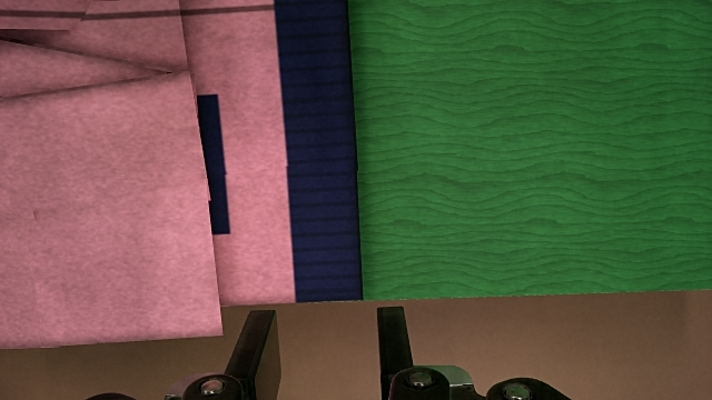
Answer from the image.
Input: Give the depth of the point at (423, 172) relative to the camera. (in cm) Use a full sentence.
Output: From the viewpoint of this photo, the point at (423, 172) is 27.7 cm away.
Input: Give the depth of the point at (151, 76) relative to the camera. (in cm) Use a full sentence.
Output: From the viewpoint of this photo, the point at (151, 76) is 25.1 cm away.
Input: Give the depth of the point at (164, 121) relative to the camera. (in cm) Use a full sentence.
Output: From the viewpoint of this photo, the point at (164, 121) is 25.6 cm away.
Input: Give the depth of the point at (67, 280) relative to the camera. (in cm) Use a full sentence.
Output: From the viewpoint of this photo, the point at (67, 280) is 27.3 cm away.
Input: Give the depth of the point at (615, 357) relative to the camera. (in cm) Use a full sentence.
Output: From the viewpoint of this photo, the point at (615, 357) is 37.4 cm away.
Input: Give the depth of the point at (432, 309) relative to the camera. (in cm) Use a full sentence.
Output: From the viewpoint of this photo, the point at (432, 309) is 37.0 cm away.
